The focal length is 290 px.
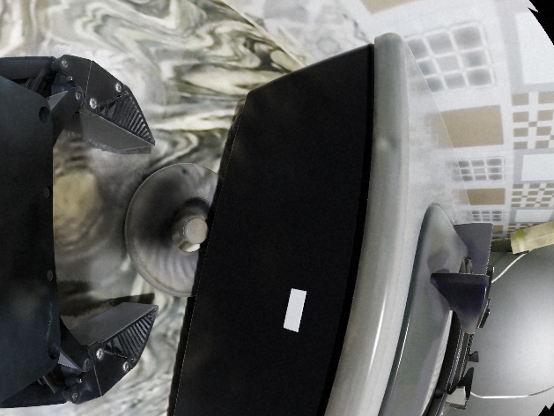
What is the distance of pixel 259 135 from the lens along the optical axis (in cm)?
19.9

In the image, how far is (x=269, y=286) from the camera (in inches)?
5.86

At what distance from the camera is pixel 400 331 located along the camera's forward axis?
0.119 meters

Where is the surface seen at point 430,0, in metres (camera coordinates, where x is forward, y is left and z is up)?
(0.202, -0.149, 0.200)

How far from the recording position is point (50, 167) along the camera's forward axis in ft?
0.213

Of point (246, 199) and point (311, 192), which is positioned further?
point (246, 199)

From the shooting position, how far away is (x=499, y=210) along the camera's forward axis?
0.616 meters

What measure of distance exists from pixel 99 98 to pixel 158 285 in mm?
137

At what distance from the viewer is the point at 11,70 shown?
0.192 ft

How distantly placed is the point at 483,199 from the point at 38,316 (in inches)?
30.92

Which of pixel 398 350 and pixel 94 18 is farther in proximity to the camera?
pixel 94 18

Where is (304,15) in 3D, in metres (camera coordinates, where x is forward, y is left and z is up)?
(0.264, -0.032, 0.207)

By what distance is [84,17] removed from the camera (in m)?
0.155

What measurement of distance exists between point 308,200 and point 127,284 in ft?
0.461

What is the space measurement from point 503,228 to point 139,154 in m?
0.995

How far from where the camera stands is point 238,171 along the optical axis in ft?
0.662

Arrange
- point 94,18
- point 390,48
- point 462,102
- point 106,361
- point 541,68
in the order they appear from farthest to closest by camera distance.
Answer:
point 462,102, point 541,68, point 94,18, point 390,48, point 106,361

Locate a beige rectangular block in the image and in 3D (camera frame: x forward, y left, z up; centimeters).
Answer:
(517,240), at (61.2, -67.3, -7.5)
